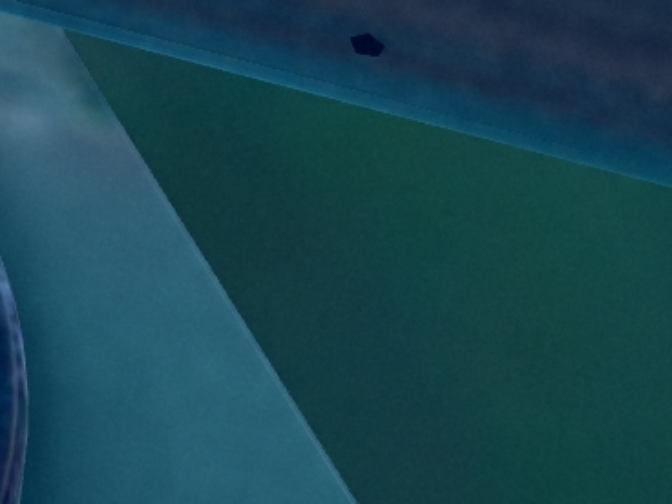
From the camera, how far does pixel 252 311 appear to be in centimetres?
90.0

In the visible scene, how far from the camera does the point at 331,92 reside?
0.535m

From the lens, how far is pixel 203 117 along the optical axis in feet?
3.003

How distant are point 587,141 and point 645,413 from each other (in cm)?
37.5

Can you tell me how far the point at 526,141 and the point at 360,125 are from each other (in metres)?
0.386

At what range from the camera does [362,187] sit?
912mm

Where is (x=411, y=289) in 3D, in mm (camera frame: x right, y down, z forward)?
(13, 7, 905)

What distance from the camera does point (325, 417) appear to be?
893mm

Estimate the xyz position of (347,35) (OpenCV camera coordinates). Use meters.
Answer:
(0.001, -0.022, 0.523)

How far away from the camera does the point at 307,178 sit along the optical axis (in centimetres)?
91.2

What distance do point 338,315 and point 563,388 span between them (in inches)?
1.61

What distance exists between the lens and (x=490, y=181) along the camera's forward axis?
3.002 ft

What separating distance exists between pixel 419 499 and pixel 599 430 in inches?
1.35

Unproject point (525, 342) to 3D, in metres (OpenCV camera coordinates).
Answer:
(0.033, 0.016, 0.903)

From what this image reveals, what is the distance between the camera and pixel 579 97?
1.709 feet

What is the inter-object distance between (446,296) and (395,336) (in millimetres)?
12

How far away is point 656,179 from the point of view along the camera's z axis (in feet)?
1.750

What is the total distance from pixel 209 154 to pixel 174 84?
15 mm
